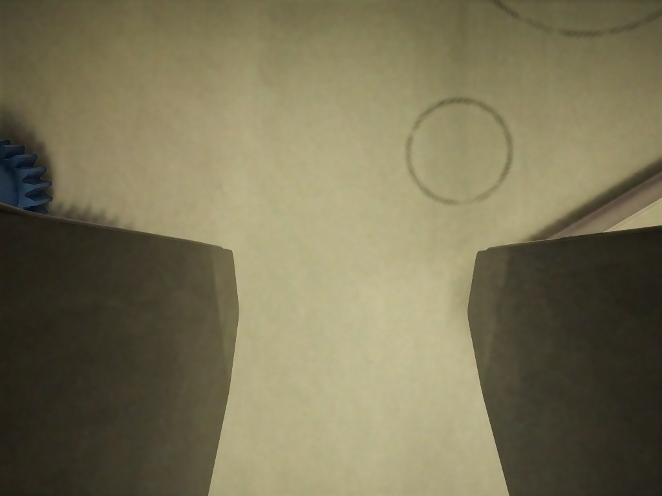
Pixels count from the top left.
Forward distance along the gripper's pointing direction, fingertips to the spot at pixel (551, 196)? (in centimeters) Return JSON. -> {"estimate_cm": 6.2}
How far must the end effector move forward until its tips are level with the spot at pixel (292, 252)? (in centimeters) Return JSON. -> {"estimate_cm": 5.5}
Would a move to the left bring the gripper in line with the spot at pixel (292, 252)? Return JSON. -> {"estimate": true}
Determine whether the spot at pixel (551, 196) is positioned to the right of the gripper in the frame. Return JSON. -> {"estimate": true}
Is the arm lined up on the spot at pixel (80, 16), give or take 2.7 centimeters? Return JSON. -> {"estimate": false}
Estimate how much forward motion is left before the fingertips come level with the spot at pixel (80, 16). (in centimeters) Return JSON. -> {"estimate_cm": 8.2}
